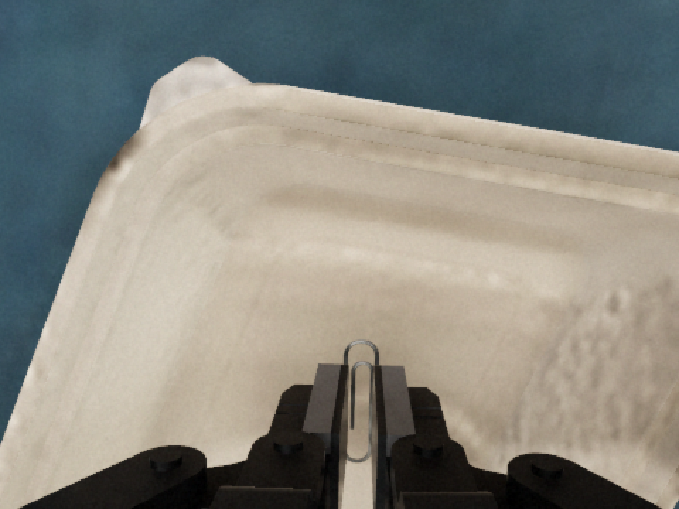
Question: How much distance separates the camera from the point at (635, 289)?
[1] 78 millimetres
[2] 149 millimetres
[3] 21 millimetres
[4] 41 millimetres
Answer: 2

Question: Would the point at (273, 340) be more than 300 millimetres from the camera in this shot?
[1] No
[2] Yes
Answer: 1

Question: Estimate depth: the point at (232, 197).
[1] 47 millimetres
[2] 85 millimetres
[3] 153 millimetres
Answer: 3

